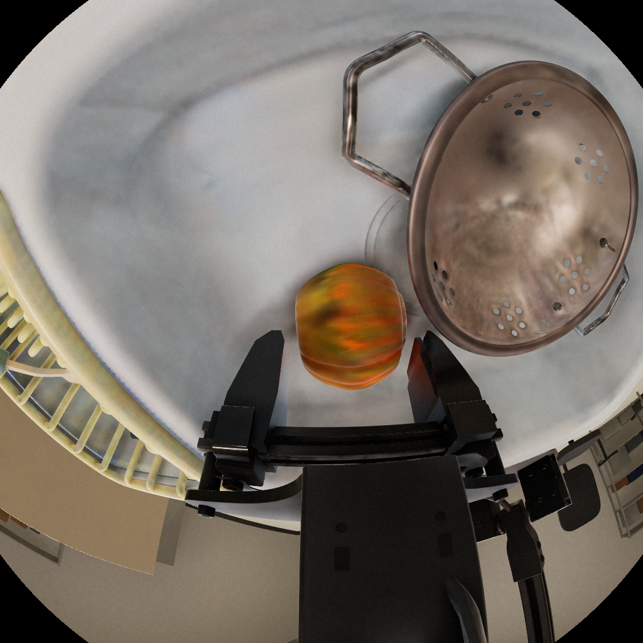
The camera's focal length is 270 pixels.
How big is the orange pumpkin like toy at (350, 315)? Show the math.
True size ≈ 5.3 cm
Edge pixels: (346, 263), (356, 391)
Size in the image = √((356 − 346)² + (391 − 263)²) = 128 px
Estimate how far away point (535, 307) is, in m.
0.09
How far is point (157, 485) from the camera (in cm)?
13.6
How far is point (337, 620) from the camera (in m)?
0.02
